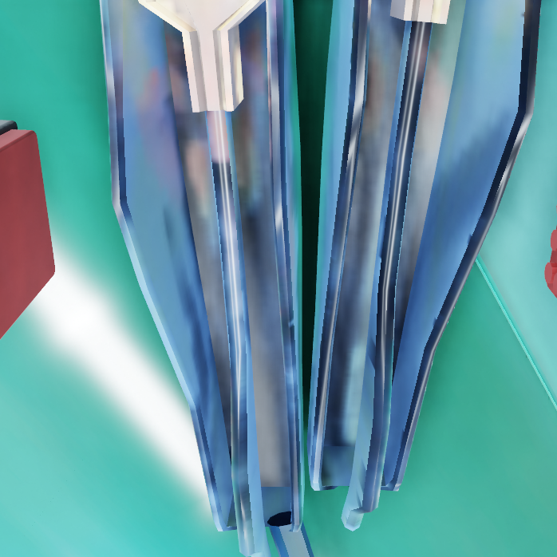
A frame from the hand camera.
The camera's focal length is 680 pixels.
Lining my fingers up with the spot at (443,117) takes a sideways move of 2.3 cm right.
Lining my fingers up with the spot at (357,378) takes a sideways move of 1.0 cm right.
Lining my fingers up with the spot at (458,85) takes a sideways move of 2.4 cm right.
For the fingers to point right at the spot at (357,378), the wrist-cam view says move down.
